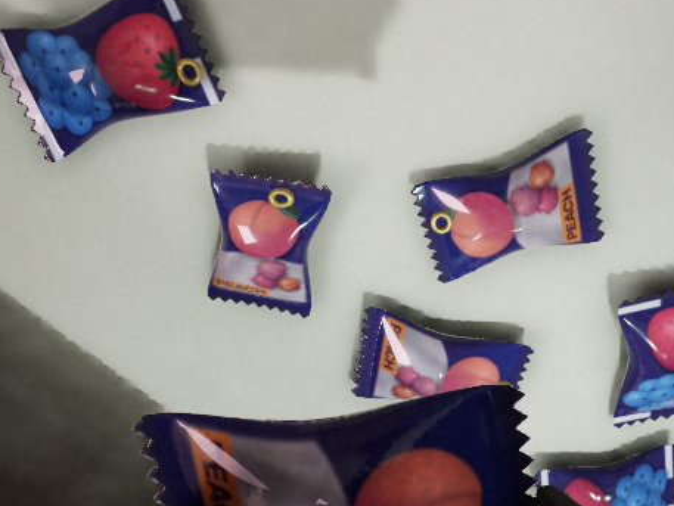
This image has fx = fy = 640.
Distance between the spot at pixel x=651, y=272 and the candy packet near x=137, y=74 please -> approximately 17.6 centimeters
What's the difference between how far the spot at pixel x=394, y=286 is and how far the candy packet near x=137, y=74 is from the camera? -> approximately 3.4 centimeters
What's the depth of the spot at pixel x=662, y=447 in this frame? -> approximately 23.2 centimeters
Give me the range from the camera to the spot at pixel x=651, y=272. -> approximately 21.4 centimeters
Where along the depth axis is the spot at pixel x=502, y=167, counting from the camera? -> approximately 20.3 centimeters
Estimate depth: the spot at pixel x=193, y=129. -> approximately 20.5 centimeters
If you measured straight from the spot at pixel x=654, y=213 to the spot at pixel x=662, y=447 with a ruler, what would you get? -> approximately 9.1 centimeters
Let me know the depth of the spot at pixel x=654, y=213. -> approximately 20.6 centimeters
